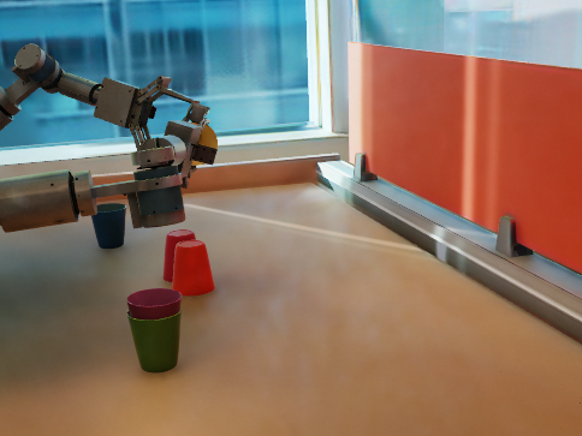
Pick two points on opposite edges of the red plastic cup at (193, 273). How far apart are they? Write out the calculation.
Actual size ≈ 9.8 cm
Edges: (193, 240), (193, 295)
Size in the image = 295 - 240 = 55 px
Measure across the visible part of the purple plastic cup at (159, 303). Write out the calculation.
Actual size ≈ 7.2 cm
Edges: (128, 306), (181, 301)
Size in the image = sqrt((181 - 128)^2 + (306 - 301)^2) = 53 px
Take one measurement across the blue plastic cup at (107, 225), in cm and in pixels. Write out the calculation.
Actual size ≈ 6.4 cm
Edges: (94, 225), (125, 225)
Size in the image = 125 - 94 = 31 px
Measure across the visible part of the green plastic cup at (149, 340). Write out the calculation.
Actual size ≈ 6.4 cm
Edges: (133, 342), (180, 339)
Size in the image = sqrt((180 - 133)^2 + (342 - 339)^2) = 47 px
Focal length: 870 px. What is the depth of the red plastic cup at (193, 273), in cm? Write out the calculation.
Distance = focal length * actual size / size in the image = 870 * 9.8 / 55 = 155.0 cm
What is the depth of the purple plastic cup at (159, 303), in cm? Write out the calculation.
Distance = focal length * actual size / size in the image = 870 * 7.2 / 53 = 118.2 cm
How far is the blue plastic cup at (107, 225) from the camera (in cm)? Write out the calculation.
Distance = focal length * actual size / size in the image = 870 * 6.4 / 31 = 179.6 cm
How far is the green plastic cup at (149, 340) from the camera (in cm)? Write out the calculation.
Distance = focal length * actual size / size in the image = 870 * 6.4 / 47 = 118.5 cm
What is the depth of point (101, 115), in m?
1.722
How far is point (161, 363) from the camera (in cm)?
121.9
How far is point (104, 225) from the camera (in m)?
1.824
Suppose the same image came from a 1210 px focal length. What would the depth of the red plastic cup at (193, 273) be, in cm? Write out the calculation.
Distance = focal length * actual size / size in the image = 1210 * 9.8 / 55 = 215.6 cm
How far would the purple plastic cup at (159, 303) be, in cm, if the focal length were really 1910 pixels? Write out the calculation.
Distance = focal length * actual size / size in the image = 1910 * 7.2 / 53 = 259.5 cm
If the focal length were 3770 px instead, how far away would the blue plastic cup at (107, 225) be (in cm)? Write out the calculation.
Distance = focal length * actual size / size in the image = 3770 * 6.4 / 31 = 778.3 cm
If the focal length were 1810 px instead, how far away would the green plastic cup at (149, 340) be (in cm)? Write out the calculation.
Distance = focal length * actual size / size in the image = 1810 * 6.4 / 47 = 246.5 cm
